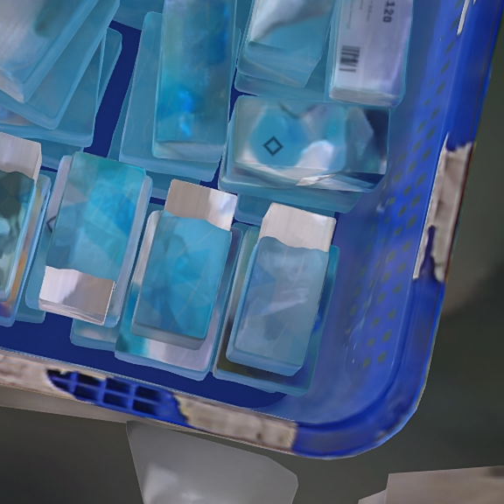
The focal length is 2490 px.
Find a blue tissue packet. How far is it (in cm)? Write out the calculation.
Position in the image: (82, 225)
Opposite edges: (81, 272), (110, 159)
Size in pixels = √((110 - 81)² + (272 - 159)²) = 117 px
Actual size ≈ 10.4 cm
Distance = focal length × actual size / size in pixels = 2490 × 10.4 / 117 = 221.3 cm
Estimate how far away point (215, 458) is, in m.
2.675
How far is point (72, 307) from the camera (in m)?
2.206
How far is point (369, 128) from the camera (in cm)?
221.6
